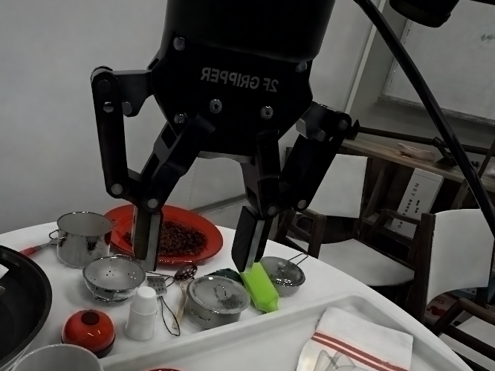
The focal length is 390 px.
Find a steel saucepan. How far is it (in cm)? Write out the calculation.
Location: (88, 238)
Edges: (54, 230), (109, 247)
Size in the image = √((109 - 54)² + (247 - 230)²) = 58 px
Real size ≈ 9.6 cm
Depth = focal length × real size / size in the image = 390 × 9.6 / 58 = 64.6 cm
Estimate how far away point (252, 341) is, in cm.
58.9
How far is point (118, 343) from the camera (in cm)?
53.9
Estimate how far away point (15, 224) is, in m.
0.89
